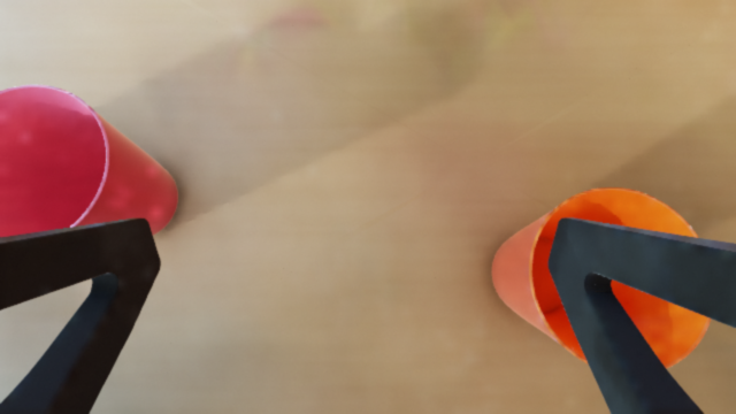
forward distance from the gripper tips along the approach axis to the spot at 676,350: 2.9 cm.
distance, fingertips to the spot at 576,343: 14.5 cm.
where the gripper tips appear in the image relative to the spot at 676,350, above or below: Above.
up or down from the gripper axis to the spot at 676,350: Down.
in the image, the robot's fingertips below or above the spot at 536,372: Above.
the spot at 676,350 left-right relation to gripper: Right.
